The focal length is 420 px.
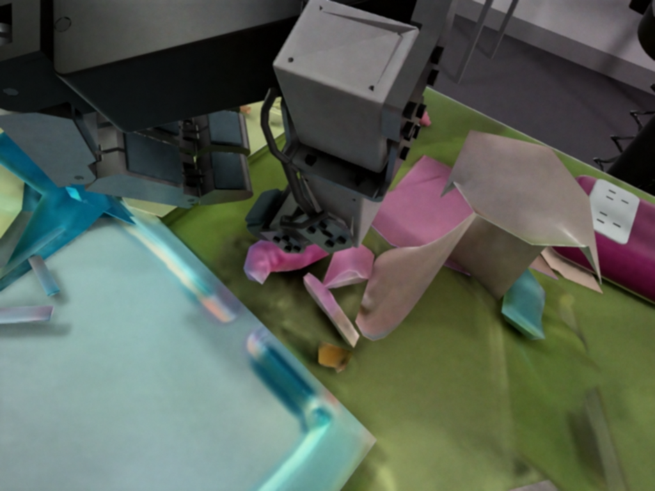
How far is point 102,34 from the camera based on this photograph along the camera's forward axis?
4.94 inches

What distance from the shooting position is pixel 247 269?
258mm

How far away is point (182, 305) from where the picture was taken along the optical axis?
25.0 centimetres

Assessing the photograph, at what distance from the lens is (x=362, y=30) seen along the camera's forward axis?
104 millimetres

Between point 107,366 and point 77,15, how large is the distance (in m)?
0.164

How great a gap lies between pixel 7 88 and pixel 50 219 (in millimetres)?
160

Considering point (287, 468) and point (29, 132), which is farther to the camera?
point (287, 468)

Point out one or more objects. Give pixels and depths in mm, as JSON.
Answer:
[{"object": "beige curved paper", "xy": [489, 178], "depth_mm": 210}, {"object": "flat beige offcut", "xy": [570, 271], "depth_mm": 337}]

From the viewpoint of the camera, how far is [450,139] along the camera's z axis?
44.4 cm

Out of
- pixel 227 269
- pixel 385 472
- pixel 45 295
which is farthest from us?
pixel 227 269

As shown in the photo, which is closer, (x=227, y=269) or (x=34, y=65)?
(x=34, y=65)

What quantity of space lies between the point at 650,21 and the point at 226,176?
9.37 inches

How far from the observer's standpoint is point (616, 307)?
0.321m

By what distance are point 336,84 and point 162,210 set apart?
23.7 centimetres

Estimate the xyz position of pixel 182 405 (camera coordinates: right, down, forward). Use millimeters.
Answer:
(-73, 80, 209)

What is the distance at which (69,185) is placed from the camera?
192 millimetres

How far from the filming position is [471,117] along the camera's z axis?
484 mm

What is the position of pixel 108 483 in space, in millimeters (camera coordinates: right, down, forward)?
(-92, 100, 175)
